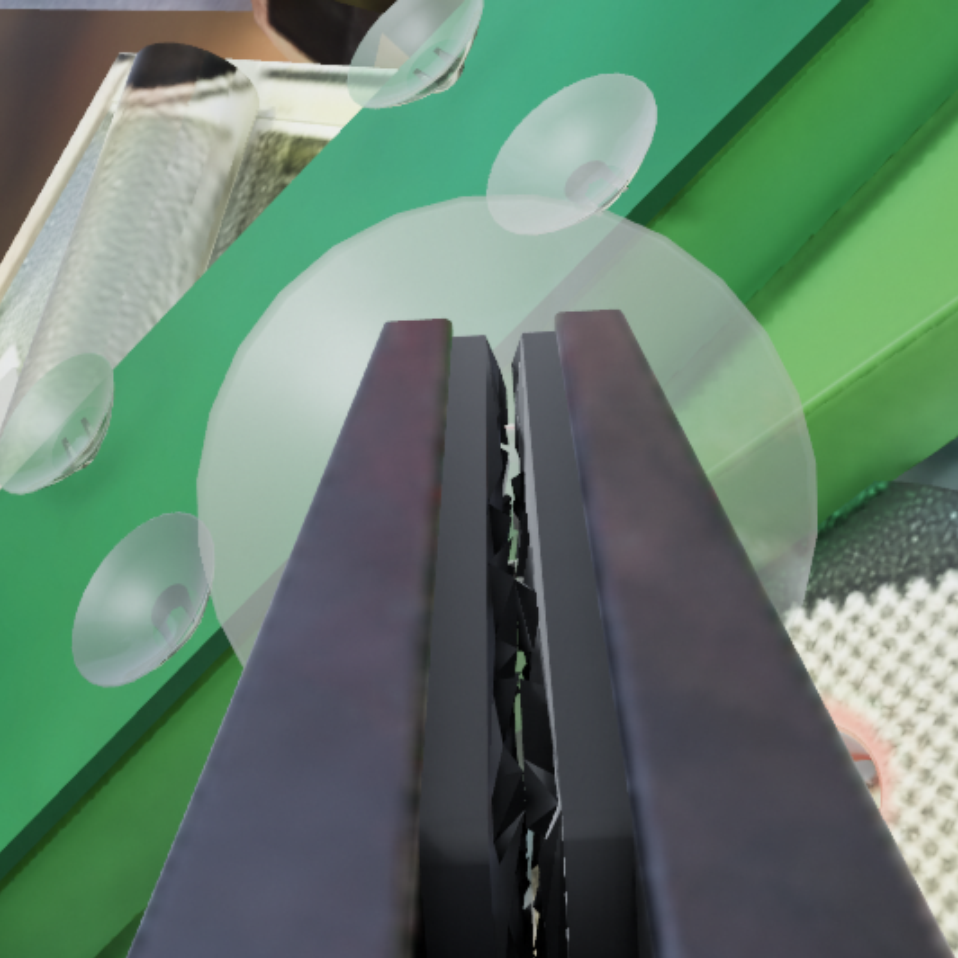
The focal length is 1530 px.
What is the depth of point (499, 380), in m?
0.09
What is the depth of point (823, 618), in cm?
34.9
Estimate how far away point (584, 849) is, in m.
0.04
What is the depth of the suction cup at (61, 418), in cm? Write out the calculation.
Real size: about 4.2 cm
Edge pixels: (24, 493), (94, 353)
Size in pixels = sqrt((94 - 24)^2 + (493 - 353)^2) = 157 px
Distance from the camera = focal length * real size / size in pixels = 1530 * 4.2 / 157 = 40.9 cm
